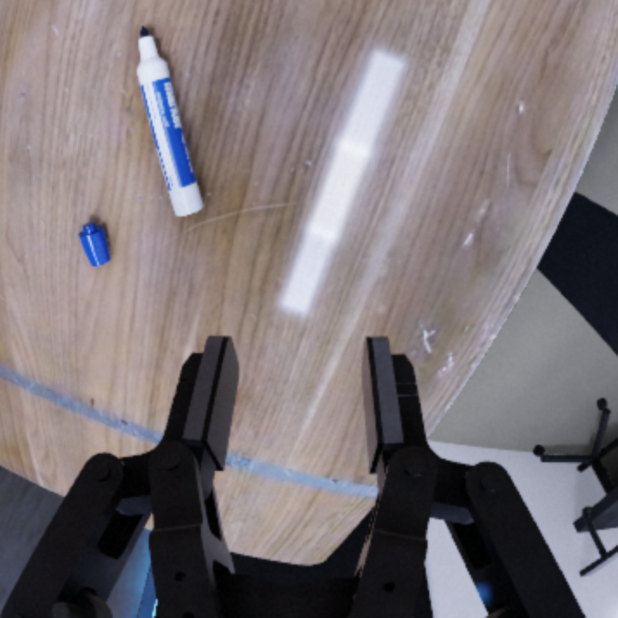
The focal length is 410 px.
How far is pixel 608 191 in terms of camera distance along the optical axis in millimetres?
1050

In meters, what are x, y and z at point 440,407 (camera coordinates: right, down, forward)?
(0.110, 0.086, 0.332)

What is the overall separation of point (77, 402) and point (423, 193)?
354mm

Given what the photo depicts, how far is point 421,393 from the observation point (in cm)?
32.3

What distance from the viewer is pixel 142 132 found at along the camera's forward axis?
223 millimetres

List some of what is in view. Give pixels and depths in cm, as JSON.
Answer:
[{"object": "blue pen cap", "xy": [96, 258], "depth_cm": 25.1}]

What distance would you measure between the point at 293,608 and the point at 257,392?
257 millimetres

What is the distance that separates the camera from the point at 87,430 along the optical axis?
0.370m

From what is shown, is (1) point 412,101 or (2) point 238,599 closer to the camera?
(2) point 238,599

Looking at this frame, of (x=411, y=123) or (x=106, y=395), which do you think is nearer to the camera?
(x=411, y=123)

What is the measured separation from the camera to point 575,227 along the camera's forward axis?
51.4cm

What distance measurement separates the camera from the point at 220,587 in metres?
0.075

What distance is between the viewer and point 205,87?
208 millimetres

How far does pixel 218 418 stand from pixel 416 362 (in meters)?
0.222

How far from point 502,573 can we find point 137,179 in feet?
0.873

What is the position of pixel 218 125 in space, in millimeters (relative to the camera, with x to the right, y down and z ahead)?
(-54, -106, 220)

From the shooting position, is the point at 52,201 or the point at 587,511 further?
the point at 587,511

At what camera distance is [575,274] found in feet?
1.638
